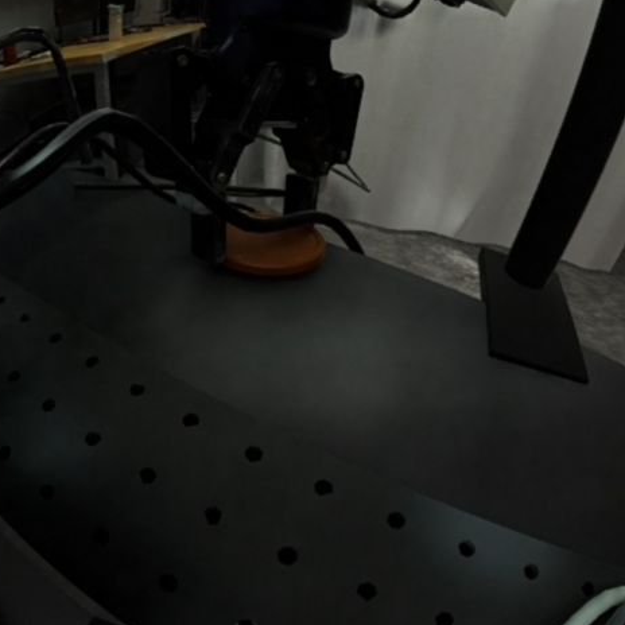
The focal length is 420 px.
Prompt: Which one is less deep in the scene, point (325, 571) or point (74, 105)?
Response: point (325, 571)

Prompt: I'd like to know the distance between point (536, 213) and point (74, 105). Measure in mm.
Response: 298

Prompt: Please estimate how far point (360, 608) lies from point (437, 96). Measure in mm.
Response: 1830

